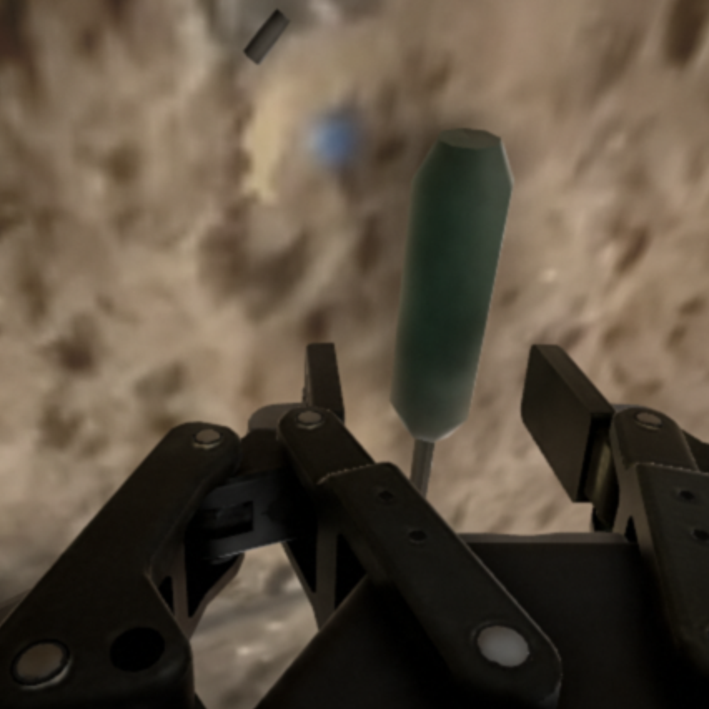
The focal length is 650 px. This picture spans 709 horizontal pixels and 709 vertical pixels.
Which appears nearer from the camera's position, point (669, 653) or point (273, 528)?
point (669, 653)

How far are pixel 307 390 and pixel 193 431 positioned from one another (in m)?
0.032

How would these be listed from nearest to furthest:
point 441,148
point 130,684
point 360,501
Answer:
point 130,684, point 360,501, point 441,148

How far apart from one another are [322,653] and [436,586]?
0.015 m

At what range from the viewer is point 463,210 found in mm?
154

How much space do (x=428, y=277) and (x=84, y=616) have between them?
4.56 inches

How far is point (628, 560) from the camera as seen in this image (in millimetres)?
94

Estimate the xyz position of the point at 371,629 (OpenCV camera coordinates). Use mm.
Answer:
(2, 33, 80)

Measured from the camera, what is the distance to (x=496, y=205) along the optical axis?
0.511 ft

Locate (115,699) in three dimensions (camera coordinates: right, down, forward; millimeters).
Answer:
(-24, 35, 67)

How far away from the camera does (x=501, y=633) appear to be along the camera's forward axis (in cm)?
7.1

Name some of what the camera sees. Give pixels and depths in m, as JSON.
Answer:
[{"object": "green handled screwdriver", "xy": [453, 190], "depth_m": 0.153}]

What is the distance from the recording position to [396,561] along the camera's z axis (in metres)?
0.081

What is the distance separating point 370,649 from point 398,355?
119 millimetres

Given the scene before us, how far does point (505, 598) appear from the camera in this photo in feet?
0.252

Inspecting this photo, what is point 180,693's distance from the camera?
71mm

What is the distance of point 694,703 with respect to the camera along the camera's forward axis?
0.072 metres
